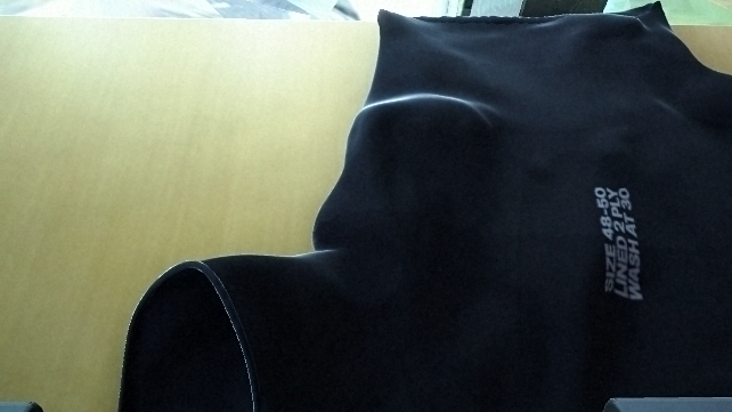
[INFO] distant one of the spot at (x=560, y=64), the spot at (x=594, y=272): the spot at (x=560, y=64)
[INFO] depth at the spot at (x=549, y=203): 27 cm
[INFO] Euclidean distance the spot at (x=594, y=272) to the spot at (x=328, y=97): 18 cm
